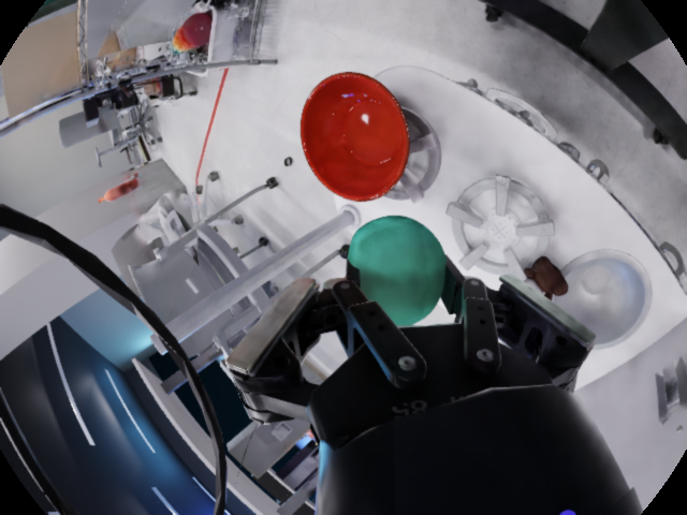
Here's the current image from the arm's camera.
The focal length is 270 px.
1. From where this photo was taken, how far away is pixel (x=468, y=29)? Tell me briefly.
The depth is 46.8 cm.
2. From where this photo was taken, how far away is the red bowl located at (x=351, y=156)? Tell me briefly.
The depth is 36.1 cm.
3. From where this photo was taken, how far away is pixel (x=608, y=367)? Tell me briefly.
The depth is 24.8 cm.
4. From where this photo was taken, how far away is pixel (x=357, y=421)? Tell me briefly.
The depth is 6.2 cm.
5. From where this photo was taken, how far away is pixel (x=318, y=97)? Tell me briefly.
The depth is 29.7 cm.
6. From where this photo was taken, how far away is pixel (x=471, y=230)? Tell me briefly.
The depth is 32.3 cm.
7. What depth does the camera see pixel (x=353, y=196) at? Tell me briefly.
Close to 33.3 cm.
8. Please give distance of the red bowl located at (x=351, y=156) from pixel (x=357, y=421). Tell me briefly.
Close to 35.1 cm.
